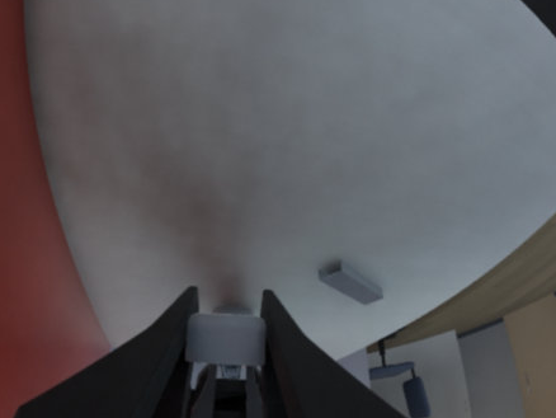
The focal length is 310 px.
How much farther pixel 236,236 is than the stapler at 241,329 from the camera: 4.6cm.
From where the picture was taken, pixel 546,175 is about 10.7cm away.
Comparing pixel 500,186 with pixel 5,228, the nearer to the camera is pixel 5,228.
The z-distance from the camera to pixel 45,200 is 9.5cm.
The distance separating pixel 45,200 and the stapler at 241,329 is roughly 8.9cm.
